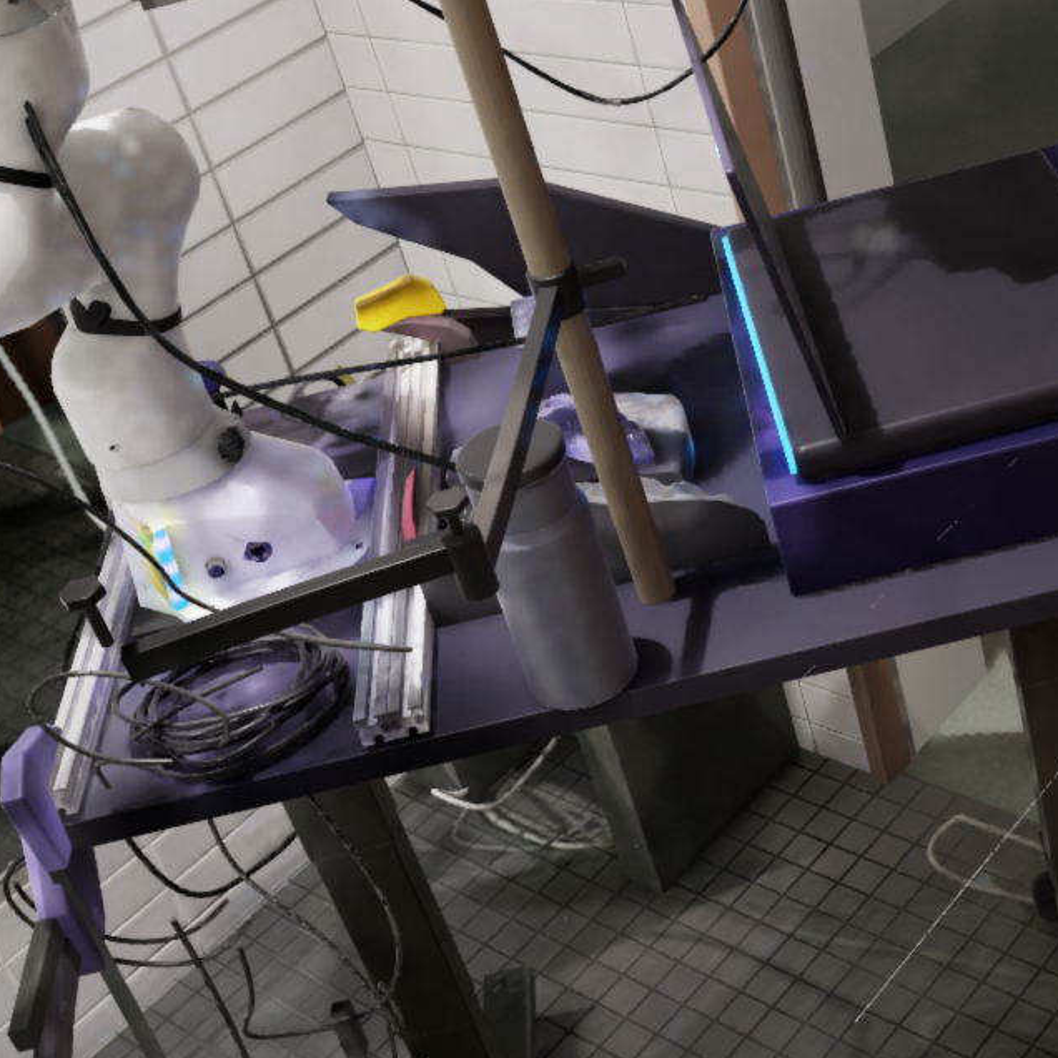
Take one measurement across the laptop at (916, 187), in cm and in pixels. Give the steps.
Physical size: about 29.9 cm
Opposite edges: (722, 238), (1044, 154)
Size in pixels = sqrt((1044 - 722)^2 + (238 - 154)^2) = 333 px
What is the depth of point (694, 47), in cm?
153.2
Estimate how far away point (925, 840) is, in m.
2.557
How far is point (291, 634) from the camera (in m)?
1.429
